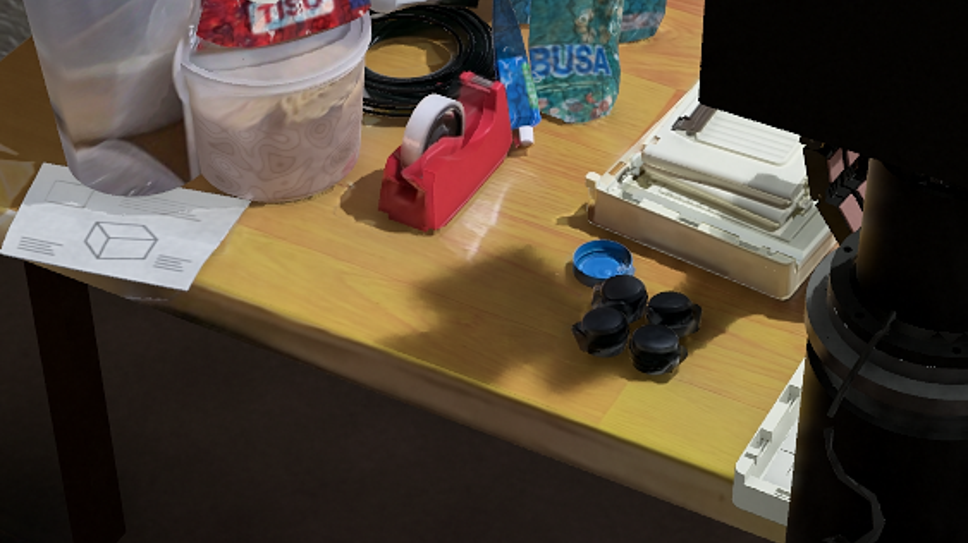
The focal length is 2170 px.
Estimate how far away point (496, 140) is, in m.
2.20
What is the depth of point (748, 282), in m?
2.07
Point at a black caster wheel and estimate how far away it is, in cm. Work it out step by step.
Position in the image: (650, 346)
Endpoints: (629, 348), (686, 348)
Size in pixels = 686 - 629 = 57 px
True size ~ 5.1 cm
Distance = focal length * true size / size in pixels = 2170 * 5.1 / 57 = 194.2 cm
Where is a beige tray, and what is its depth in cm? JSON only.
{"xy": [654, 234], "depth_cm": 210.3}
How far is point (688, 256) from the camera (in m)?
2.09
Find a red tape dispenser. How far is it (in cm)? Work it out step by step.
Position in the image: (477, 136)
Endpoints: (408, 226), (490, 79)
Size in pixels = sqrt((490 - 408)**2 + (226 - 79)**2) = 168 px
True size ~ 17.6 cm
Distance = focal length * true size / size in pixels = 2170 * 17.6 / 168 = 227.3 cm
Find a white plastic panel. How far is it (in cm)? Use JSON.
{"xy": [807, 239], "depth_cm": 205.1}
